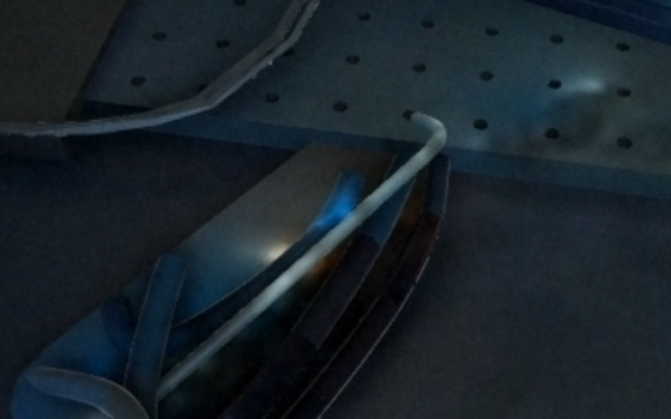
Please report the distance between the lens and point column 100, row 404.
(A) 9.2 inches
(B) 4.7 inches
Answer: A
If you stretched a string from point column 480, row 363 straight to point column 100, row 404, how long would it be?
(A) 3.0 inches
(B) 2.0 inches
(C) 4.4 inches
(D) 1.4 inches
Answer: C
Does the camera see point column 480, row 363 from a shorter distance than point column 24, row 26?
(A) Yes
(B) No
Answer: A
From where this photo was taken, how far away is point column 273, row 339?
(A) 2.2 inches
(B) 10.1 inches
(C) 1.0 inches
(D) 4.7 inches
Answer: B
Point column 146, row 389 vs point column 254, row 130, which is nearer the lens?
(A) point column 254, row 130
(B) point column 146, row 389
Answer: B
From this vantage point, how far off is point column 466, row 79?
(A) 7.4 inches
(B) 34.9 inches
(C) 12.4 inches
(D) 20.8 inches
Answer: C
Distance of point column 254, row 130 relative to point column 273, row 339?
(A) 5.4 inches
(B) 2.1 inches
(C) 3.4 inches
Answer: C
